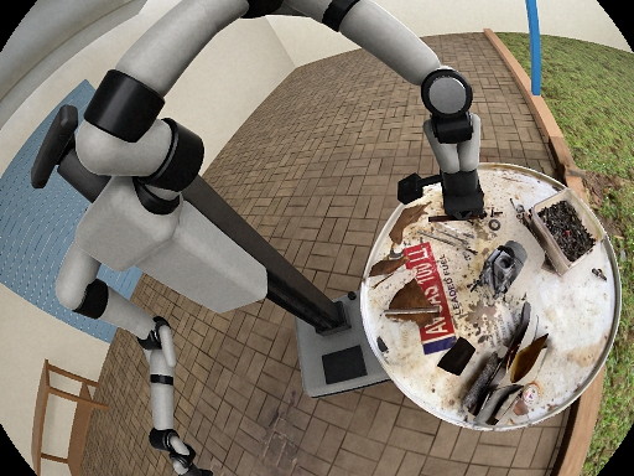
Prompt: Work out whether the yellow-brown curved scrap at [526, 362] or the plastic tub at [538, 231] is the more distant one. Reply in plain English.
Response: The plastic tub is more distant.

Prompt: Work out whether pixel [545, 243] or the folded grey sheet at [488, 412] is the more distant one. Reply in plain English.
Response: Pixel [545, 243] is more distant.

Prompt: Work out whether pixel [98, 180] or pixel [109, 124] is the more distant one. Reply in plain English.
Response: Pixel [98, 180] is more distant.

